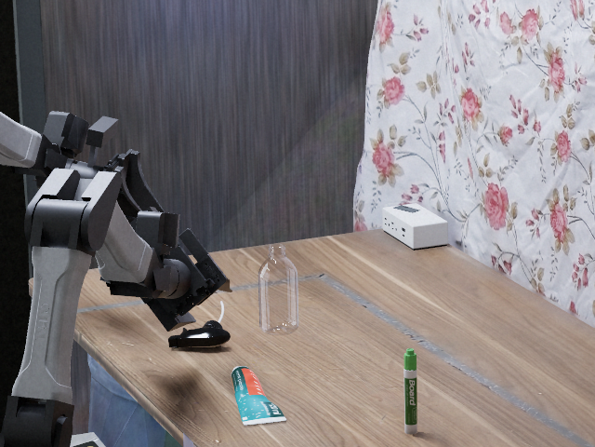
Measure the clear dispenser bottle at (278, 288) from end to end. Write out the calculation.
Actual size ≈ 14.2 cm
Edge pixels: (278, 243), (278, 335)
Apparent size = 335 − 243 = 92 px
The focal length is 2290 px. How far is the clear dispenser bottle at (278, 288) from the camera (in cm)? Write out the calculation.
Distance from the camera = focal length × actual size ÷ apparent size = 2290 × 14.2 ÷ 92 = 353.5 cm
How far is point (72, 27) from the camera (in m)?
5.090
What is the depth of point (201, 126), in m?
5.265
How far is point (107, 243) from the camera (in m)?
3.059
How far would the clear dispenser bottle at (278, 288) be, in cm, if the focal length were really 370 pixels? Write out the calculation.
Distance from the camera = focal length × actual size ÷ apparent size = 370 × 14.2 ÷ 92 = 57.1 cm
